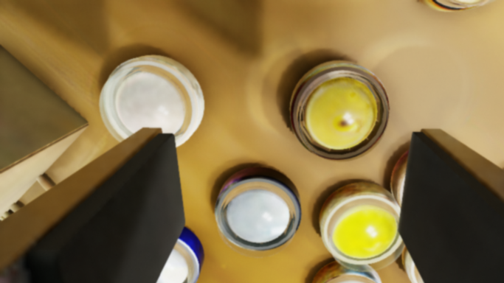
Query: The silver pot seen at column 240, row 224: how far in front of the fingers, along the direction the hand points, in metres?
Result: 0.056 metres
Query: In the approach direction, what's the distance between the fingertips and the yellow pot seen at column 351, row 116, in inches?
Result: 2.2 inches
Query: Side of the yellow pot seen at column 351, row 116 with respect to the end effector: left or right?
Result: right
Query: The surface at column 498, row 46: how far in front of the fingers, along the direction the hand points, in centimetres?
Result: 7.5 centimetres
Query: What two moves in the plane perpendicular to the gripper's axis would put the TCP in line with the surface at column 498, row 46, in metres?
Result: 0.082 metres right, 0.023 metres up
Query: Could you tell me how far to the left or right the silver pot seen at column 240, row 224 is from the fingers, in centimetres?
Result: 2.1 centimetres left
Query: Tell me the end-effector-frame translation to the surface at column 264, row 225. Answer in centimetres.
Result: 1.0 centimetres left, 4.8 centimetres down, 5.5 centimetres forward
